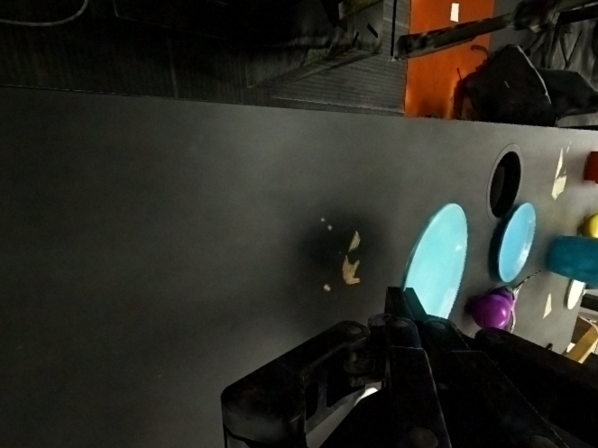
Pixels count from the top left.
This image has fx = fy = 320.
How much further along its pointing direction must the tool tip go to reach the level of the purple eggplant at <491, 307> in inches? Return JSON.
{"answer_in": 6.6}

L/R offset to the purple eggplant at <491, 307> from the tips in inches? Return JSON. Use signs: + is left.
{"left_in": -5.3}

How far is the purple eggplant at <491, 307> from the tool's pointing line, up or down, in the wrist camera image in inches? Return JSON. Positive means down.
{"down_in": 3.3}

